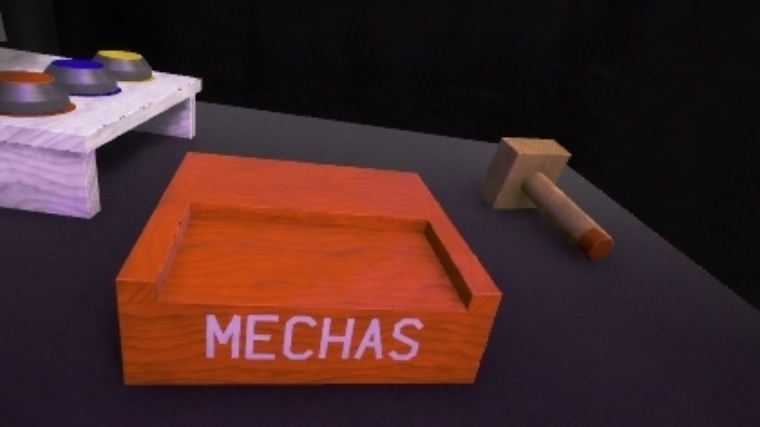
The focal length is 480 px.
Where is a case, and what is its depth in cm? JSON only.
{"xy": [241, 259], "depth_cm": 18.6}
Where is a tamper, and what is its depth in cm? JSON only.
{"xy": [520, 172], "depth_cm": 36.0}
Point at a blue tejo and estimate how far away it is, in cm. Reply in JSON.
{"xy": [102, 80], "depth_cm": 31.5}
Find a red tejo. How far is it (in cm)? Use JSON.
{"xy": [29, 94], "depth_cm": 25.6}
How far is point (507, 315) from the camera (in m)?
0.245
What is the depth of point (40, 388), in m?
0.162
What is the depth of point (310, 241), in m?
0.207
